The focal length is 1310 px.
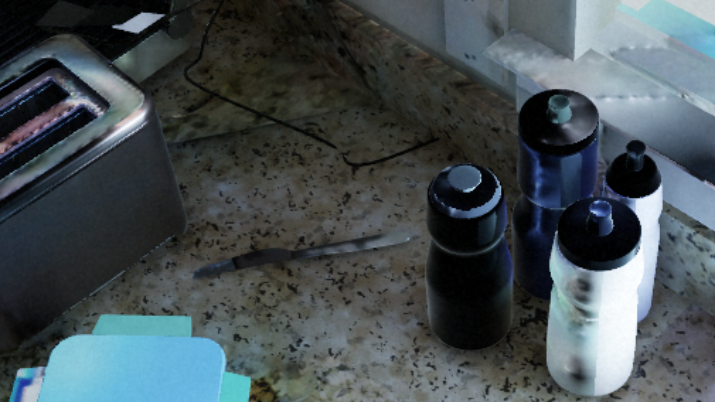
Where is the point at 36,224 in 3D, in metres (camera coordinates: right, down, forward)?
(-0.314, 0.023, 1.274)

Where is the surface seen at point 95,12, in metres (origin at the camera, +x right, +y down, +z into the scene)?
(-0.297, -0.214, 1.483)

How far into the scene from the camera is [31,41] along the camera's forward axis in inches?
61.62

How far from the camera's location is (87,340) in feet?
4.184

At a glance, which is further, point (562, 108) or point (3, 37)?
point (3, 37)

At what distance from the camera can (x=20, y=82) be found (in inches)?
53.78

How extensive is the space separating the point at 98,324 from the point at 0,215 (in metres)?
0.145

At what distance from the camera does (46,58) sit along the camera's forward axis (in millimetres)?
1376

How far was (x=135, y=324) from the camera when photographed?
128.8 centimetres

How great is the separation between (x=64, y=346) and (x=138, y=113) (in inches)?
9.46

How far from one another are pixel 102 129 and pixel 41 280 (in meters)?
0.169

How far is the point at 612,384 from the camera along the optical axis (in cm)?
126.1

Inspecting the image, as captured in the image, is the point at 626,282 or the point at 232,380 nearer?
the point at 626,282

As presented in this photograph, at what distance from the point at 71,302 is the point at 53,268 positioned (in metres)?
0.061

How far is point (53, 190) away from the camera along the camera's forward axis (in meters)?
1.266

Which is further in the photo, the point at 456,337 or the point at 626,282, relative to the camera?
the point at 456,337

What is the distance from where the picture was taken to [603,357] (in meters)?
1.223
